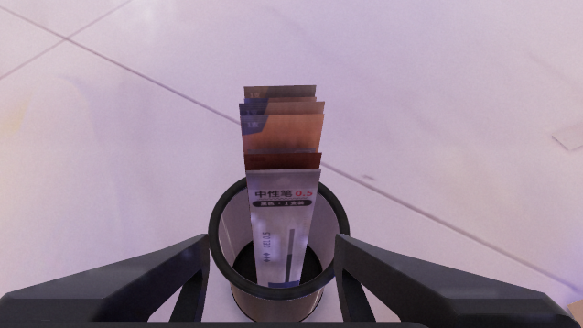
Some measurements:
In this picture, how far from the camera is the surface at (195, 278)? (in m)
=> 0.115
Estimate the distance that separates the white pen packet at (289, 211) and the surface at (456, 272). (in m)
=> 0.104
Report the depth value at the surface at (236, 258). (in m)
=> 0.307
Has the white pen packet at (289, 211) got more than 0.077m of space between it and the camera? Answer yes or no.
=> Yes.
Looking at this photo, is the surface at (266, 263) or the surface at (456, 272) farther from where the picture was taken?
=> surface at (266, 263)
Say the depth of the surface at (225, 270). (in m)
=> 0.202
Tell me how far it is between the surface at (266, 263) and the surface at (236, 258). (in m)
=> 0.093
